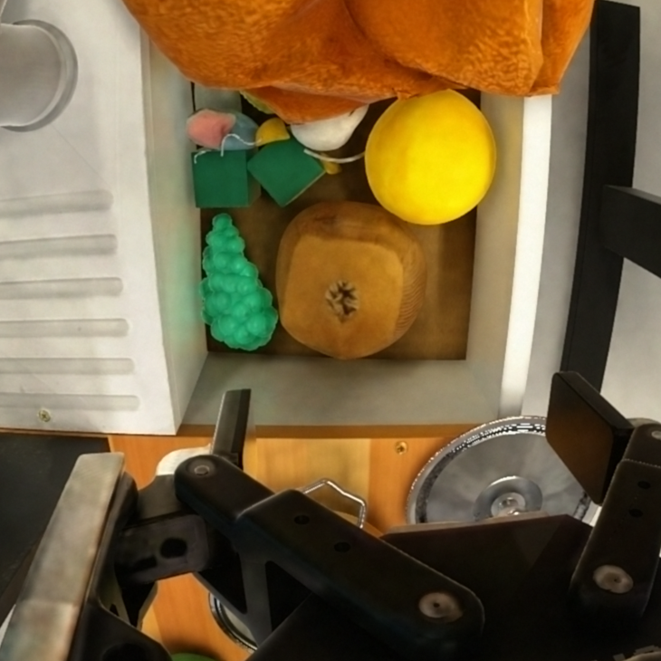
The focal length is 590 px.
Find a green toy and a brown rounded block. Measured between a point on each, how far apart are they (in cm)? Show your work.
Green toy: at (225, 309), depth: about 31.2 cm
Brown rounded block: at (349, 253), depth: about 26.4 cm
Gap across the image: about 6.6 cm
Depth gap = 31.2 - 26.4 = 4.8 cm
Distance = sqrt(gap across the image^2 + depth gap^2) = sqrt(6.6^2 + 4.8^2) = 8.2 cm
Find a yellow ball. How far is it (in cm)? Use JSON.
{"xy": [412, 169], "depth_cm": 24.0}
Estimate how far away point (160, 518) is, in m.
0.106
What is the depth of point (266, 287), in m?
0.331
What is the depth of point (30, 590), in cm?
7.3
